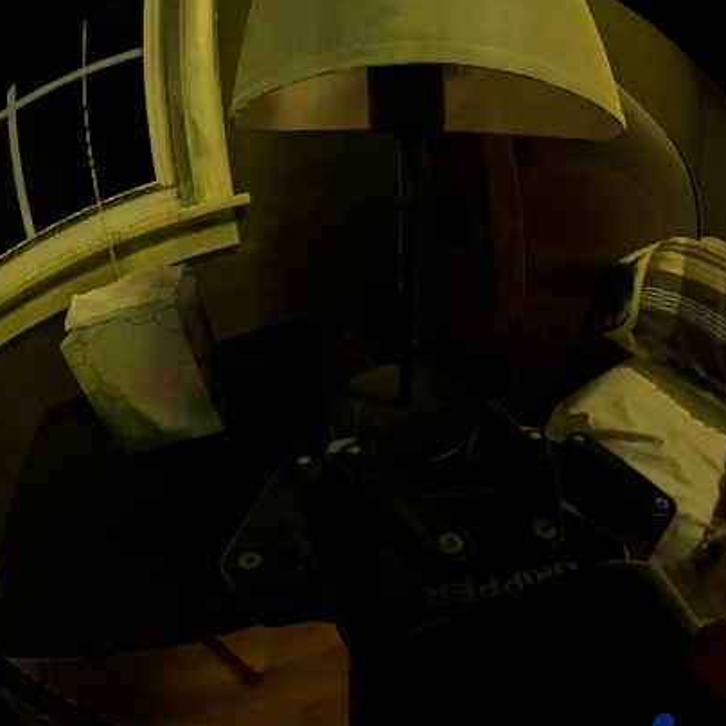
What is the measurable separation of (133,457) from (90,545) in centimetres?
9.9

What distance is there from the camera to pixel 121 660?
0.428 meters

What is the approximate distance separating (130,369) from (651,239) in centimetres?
98.3

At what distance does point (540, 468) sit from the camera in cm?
8.8

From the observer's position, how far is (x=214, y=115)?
0.344 meters

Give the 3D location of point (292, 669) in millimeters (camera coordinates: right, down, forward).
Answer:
(-171, 709, 500)

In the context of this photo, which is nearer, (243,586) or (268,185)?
(243,586)

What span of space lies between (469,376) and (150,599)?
0.398m

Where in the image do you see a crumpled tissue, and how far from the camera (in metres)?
[162,275], 0.232 metres

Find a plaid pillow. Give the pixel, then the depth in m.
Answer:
[698,297], 0.286 m

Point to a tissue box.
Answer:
(151, 398)

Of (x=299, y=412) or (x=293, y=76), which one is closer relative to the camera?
(x=293, y=76)

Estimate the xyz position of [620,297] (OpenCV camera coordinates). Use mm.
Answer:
(400, -115, 389)

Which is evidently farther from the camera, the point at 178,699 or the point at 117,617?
the point at 178,699

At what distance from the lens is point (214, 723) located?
34.7 cm

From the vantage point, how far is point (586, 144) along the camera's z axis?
0.354m

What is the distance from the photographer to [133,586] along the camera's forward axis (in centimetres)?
14.5

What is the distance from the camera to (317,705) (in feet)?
1.387

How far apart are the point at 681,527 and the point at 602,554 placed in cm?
31.3

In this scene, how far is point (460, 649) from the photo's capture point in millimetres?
29
